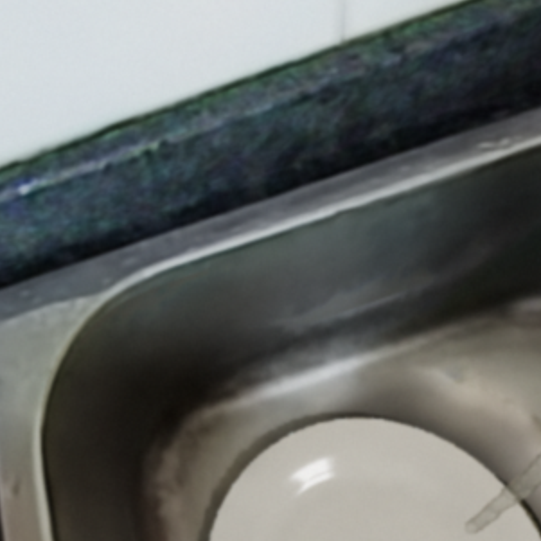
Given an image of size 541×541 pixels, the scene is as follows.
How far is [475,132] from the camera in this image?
1.301ft

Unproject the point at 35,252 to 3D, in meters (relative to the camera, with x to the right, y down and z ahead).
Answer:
(-0.139, -0.011, 0.375)

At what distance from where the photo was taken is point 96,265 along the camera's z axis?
371mm

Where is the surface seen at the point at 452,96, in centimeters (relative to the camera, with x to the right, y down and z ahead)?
(9.9, -9.8, 39.6)

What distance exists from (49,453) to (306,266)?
7.20 inches

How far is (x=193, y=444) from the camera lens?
0.478m

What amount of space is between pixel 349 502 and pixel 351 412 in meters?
0.066

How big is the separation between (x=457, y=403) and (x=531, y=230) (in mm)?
125

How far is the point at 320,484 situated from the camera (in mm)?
445

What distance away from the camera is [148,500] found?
452 millimetres

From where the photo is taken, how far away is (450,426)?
47.9 centimetres

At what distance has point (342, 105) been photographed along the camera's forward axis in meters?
0.367

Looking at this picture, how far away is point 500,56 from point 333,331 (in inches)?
8.08

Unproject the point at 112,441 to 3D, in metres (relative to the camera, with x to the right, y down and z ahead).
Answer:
(-0.104, 0.112, 0.424)

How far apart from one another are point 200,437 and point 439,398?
16.9 centimetres

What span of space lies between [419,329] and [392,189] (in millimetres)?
155

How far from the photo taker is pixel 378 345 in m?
0.501

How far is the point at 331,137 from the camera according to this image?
0.387 meters

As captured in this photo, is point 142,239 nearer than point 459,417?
Yes
